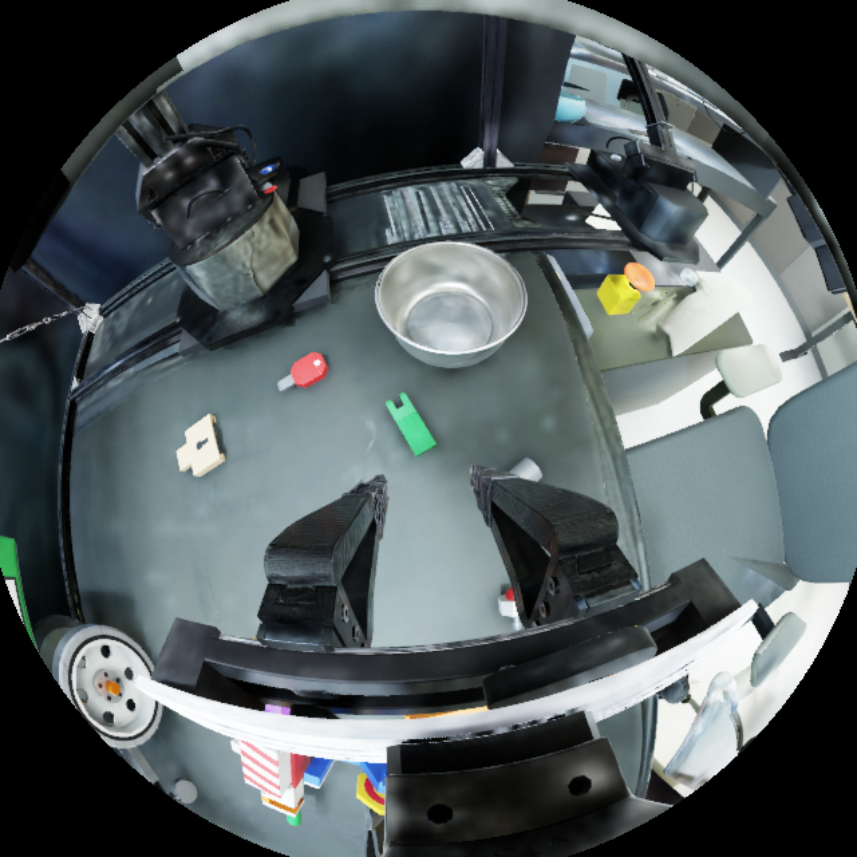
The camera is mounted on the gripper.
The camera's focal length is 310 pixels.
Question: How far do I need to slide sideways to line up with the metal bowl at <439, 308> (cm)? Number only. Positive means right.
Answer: 2.5

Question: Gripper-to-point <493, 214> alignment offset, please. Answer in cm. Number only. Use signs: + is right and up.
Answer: 10.3, 18.1

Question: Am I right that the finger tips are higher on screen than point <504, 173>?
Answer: no

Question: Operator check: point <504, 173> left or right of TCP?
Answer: right

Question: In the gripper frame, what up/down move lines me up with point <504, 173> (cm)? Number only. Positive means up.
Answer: 26.8

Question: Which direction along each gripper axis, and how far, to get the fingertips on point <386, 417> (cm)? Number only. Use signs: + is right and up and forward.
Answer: -2.5, -1.7, 10.8

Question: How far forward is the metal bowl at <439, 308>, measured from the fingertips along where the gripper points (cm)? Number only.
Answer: 17.2

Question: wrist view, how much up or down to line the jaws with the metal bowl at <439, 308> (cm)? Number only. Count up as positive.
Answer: 6.3

